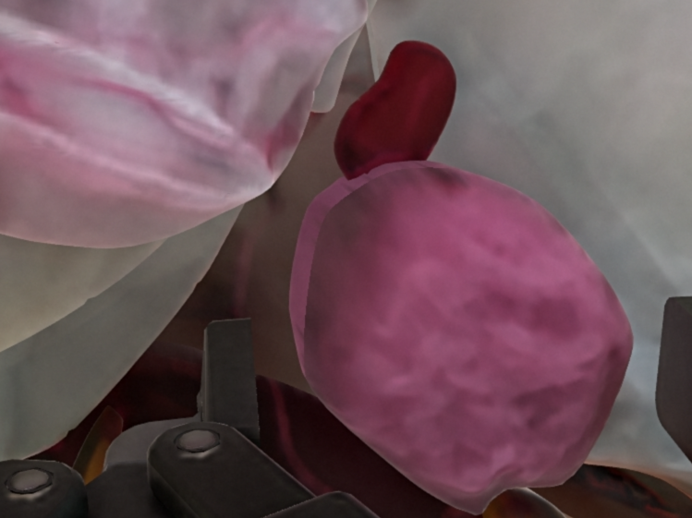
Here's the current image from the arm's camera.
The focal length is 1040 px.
### Depth of the pink rounded block at pixel (440, 375) from the viewer?
A. 22.1 centimeters
B. 15.4 centimeters
B

### For a two-finger grasp, how wide is the pink rounded block at pixel (440, 375)?
A. 4.8 centimeters
B. 2.8 centimeters
A

